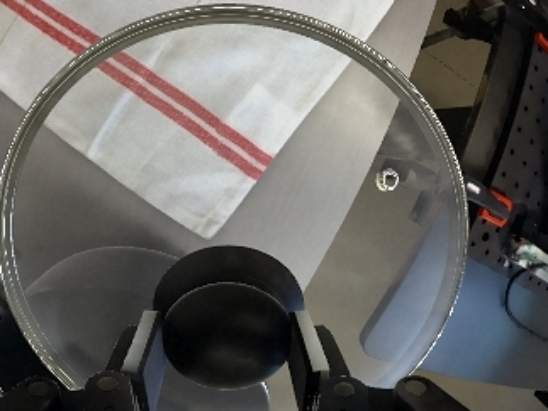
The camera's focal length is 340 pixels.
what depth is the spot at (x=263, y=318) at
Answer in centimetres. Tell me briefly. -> About 10.6 cm.
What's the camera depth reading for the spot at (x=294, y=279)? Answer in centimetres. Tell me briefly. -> 13.0 cm, roughly.
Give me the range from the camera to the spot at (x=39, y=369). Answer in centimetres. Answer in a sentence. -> It's 28.0 cm away.
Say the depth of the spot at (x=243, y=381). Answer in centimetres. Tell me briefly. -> Around 11.0 cm.
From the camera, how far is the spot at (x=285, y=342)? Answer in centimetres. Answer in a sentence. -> I'd say 11.1 cm.
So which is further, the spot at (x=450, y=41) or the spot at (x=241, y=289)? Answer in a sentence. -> The more distant is the spot at (x=450, y=41).
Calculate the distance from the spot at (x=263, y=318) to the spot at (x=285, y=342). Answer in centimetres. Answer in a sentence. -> The distance is about 1.4 cm.
